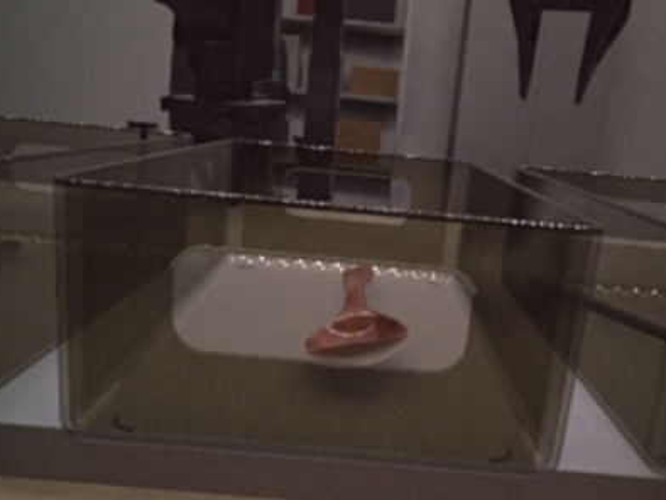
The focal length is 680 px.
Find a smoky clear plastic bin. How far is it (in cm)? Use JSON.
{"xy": [154, 247], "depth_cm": 18.0}
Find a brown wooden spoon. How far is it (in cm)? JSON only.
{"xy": [350, 326], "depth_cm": 29.4}
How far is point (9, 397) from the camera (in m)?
0.224
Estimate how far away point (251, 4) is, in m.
0.591
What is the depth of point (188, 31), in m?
0.616
